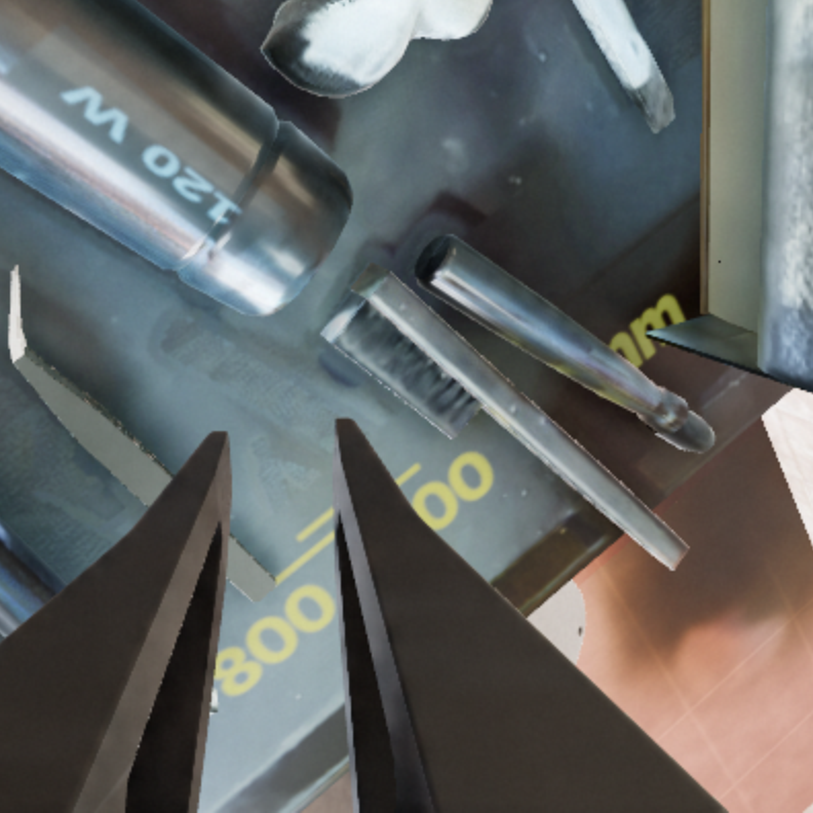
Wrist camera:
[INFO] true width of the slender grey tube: 1.5 cm
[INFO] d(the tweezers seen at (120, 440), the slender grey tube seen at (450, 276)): 9.6 cm
